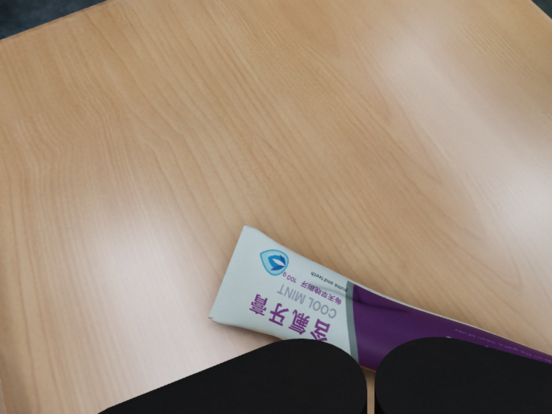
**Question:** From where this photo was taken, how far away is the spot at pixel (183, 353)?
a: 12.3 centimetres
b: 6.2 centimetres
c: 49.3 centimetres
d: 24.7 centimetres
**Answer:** d

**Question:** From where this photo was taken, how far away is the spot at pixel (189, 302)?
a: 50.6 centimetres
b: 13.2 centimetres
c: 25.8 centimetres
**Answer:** c

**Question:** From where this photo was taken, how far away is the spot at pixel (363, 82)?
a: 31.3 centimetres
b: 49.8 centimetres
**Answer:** a

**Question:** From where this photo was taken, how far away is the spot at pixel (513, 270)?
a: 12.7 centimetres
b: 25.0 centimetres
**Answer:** b

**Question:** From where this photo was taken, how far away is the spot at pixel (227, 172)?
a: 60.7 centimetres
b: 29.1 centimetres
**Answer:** b

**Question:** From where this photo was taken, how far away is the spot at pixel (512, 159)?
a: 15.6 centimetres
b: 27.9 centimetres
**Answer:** b

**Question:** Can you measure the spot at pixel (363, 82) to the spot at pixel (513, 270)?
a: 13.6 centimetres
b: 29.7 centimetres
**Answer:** a

